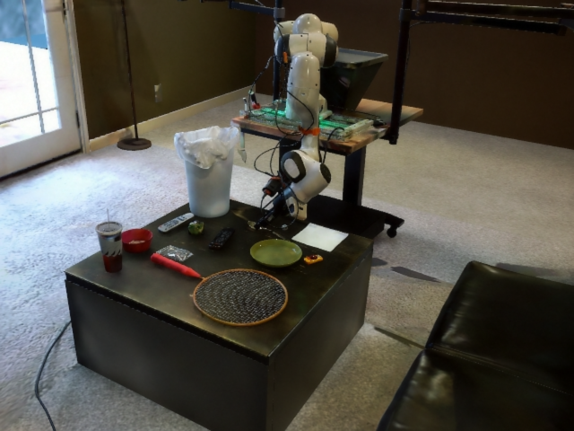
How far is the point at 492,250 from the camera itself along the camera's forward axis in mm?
2936

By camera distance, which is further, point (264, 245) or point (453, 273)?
point (453, 273)

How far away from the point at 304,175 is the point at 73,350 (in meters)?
1.090

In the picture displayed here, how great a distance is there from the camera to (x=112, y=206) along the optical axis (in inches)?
125.67

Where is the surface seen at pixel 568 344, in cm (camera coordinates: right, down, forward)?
(81.6, 37.4, 160.2)

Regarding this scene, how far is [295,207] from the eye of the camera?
1900 millimetres

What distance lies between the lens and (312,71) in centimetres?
181.5

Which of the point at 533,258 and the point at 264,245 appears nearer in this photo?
the point at 264,245

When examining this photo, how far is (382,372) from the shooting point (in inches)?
80.57

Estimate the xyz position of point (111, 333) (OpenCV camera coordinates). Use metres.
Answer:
(-0.582, 0.392, 1.833)

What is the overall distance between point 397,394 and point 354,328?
77.9 cm

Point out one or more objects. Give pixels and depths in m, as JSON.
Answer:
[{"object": "bin liner", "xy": [195, 147], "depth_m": 2.063}, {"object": "orange badminton racket", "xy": [181, 269], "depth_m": 1.837}, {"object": "green plate", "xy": [268, 256], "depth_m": 1.971}, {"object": "cup", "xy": [106, 233], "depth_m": 1.754}, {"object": "white remote control", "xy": [165, 226], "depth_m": 2.113}, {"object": "white trash bin", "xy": [211, 205], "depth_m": 2.207}]

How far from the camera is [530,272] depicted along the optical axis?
9.018 feet

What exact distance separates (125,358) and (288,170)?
83.8 cm

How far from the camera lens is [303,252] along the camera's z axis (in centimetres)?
201.6

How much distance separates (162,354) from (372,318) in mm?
969

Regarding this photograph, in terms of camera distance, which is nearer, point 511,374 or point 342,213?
point 511,374

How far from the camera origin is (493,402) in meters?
1.369
